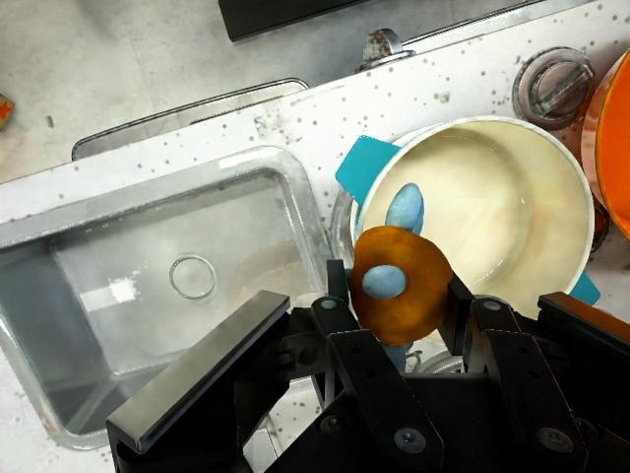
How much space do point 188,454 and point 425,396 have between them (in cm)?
5.0

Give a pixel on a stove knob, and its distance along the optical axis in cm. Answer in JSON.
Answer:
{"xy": [567, 95], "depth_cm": 24.8}

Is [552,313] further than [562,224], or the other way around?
[562,224]

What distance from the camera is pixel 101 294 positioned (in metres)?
0.36

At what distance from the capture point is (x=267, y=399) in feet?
0.37

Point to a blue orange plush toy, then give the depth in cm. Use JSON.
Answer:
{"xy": [398, 312], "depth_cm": 13.7}

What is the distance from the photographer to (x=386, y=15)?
0.77 meters

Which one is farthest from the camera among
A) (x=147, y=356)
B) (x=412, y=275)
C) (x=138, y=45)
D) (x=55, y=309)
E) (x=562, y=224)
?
(x=138, y=45)

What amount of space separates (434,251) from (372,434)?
0.09 metres

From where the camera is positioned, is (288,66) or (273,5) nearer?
(273,5)

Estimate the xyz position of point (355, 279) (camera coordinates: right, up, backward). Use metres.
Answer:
(0.015, -0.016, -0.152)

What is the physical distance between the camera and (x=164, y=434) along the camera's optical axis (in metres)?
0.08

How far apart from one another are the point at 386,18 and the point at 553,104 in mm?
619

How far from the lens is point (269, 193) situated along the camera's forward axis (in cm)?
34.7

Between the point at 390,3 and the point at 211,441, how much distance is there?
0.86m

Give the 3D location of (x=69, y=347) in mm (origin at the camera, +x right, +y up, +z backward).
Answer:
(-210, -94, -343)

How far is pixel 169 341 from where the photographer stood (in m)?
0.38

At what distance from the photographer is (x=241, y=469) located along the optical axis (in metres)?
0.07

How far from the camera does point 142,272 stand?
36.1cm
